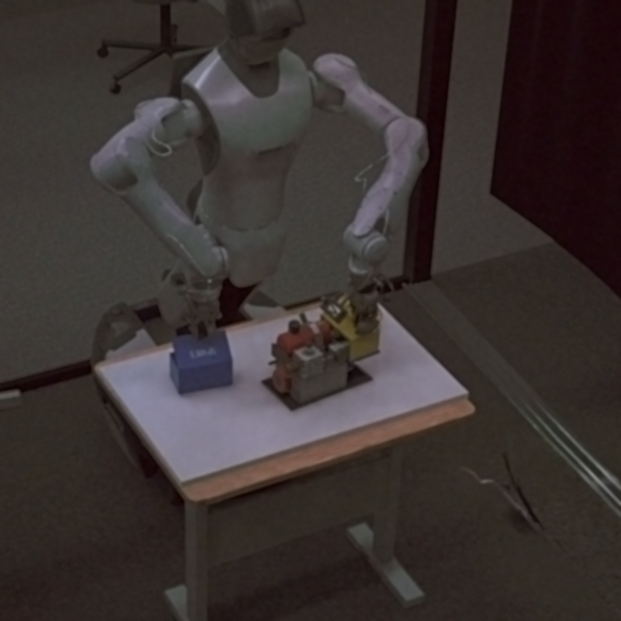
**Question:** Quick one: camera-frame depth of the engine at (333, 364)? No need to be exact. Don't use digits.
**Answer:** Three hundred ninety-seven centimetres.

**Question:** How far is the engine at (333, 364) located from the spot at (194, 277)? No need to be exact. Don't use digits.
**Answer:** Forty-five centimetres.

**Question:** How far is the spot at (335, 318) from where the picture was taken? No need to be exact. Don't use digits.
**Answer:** Three hundred eighty-two centimetres.

